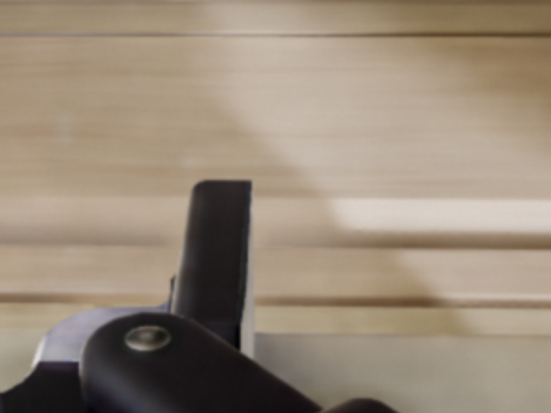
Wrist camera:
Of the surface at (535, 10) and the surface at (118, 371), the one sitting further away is the surface at (535, 10).
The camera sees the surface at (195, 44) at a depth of 46 cm.
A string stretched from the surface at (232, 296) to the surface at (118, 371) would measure 2 cm.
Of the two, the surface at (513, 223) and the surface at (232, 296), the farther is the surface at (513, 223).
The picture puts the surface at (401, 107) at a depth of 43 cm.
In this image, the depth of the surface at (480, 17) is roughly 48 cm.
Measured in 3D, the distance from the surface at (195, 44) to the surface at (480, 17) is 10 cm.
